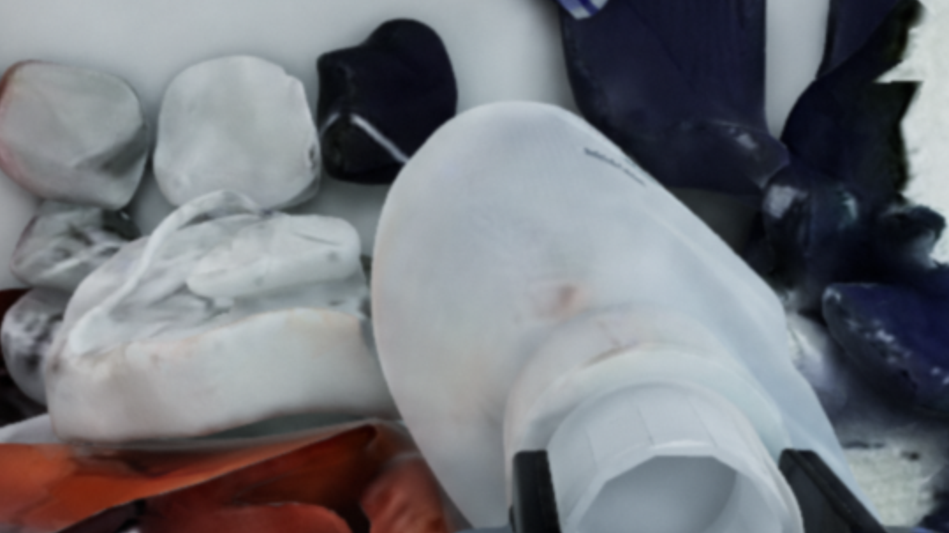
- For the tool to point directly at the black sock near x=382, y=76, does it move up or down in the camera picture?
- Up
- How far sideways must you move the gripper to be aligned with the white sock near x=273, y=148? Give it in cm.
- 14.0 centimetres to the left
- Please give the horizontal and the vertical move that line up the jaws with the laundry detergent jug near x=567, y=284. Give it in cm.
- 1.4 centimetres to the left, then 3.1 centimetres up
- How far away along the pointing direction is the black sock near x=382, y=76 from the gripper fingertips? Give it in cm.
- 27.1 centimetres
- Estimate the distance from the fingertips to the white crumpled cloth near x=252, y=303. Give it in cm.
- 21.3 centimetres
- how much do i slide the jaws over and up or down so they're lined up on the grey sock near x=66, y=134
Give it in cm.
- 24.5 centimetres to the left, then 5.7 centimetres up
- Looking at the image, how far left or right of the fingertips is the black sock near x=382, y=76? Give it in cm.
- 8.6 centimetres to the left
